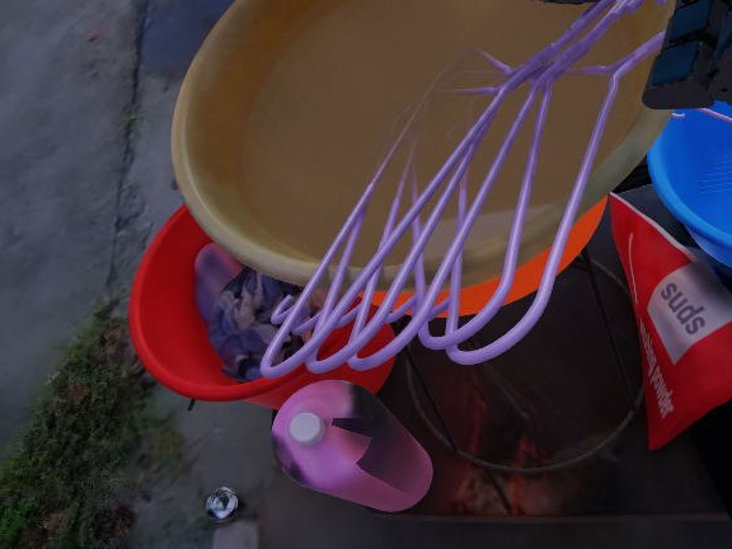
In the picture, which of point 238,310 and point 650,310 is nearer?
point 650,310

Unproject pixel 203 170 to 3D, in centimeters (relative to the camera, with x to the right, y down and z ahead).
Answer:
(-12.4, -7.9, 48.8)

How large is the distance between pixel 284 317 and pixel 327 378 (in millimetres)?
452

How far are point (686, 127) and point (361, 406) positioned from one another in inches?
25.21

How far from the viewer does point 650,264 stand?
0.812 m

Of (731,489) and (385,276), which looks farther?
(731,489)

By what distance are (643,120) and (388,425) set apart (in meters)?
0.415

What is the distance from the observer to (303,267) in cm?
39.0

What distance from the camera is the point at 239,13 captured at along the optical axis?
55.9 cm

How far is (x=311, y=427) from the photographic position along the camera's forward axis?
1.992 feet

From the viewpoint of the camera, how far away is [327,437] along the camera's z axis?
61.7 centimetres

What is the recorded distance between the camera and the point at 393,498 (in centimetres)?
77.3

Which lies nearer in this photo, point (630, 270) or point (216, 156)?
point (216, 156)

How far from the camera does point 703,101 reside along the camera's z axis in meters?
0.281

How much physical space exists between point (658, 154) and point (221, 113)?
59.1 centimetres

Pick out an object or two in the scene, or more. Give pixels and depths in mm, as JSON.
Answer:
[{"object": "light purple hanger", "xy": [311, 285], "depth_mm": 362}, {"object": "pink plastic bottle", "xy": [395, 481], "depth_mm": 722}]

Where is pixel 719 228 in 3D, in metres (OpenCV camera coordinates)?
(0.527, -0.069, 0.893)

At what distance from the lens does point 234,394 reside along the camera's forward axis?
71.2 cm
